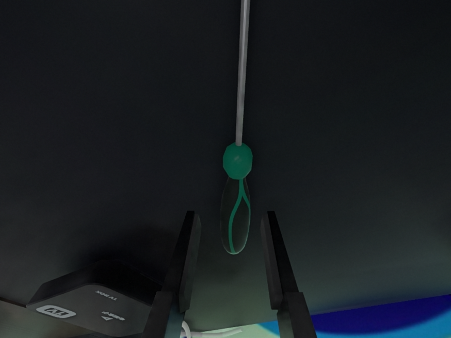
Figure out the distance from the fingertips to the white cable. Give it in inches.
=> Roughly 10.5 inches.
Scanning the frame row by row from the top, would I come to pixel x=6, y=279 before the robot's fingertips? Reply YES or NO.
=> NO.
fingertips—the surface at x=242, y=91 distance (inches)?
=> Roughly 2.8 inches.
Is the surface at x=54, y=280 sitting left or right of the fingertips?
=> Left.
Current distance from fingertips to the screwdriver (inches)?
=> Roughly 1.5 inches.
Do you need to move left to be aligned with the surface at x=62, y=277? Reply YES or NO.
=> YES.
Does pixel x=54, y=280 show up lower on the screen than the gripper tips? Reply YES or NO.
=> YES.
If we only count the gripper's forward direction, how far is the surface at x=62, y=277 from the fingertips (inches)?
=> Roughly 0.3 inches.
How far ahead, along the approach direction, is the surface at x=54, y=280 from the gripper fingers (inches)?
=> Roughly 0.3 inches.
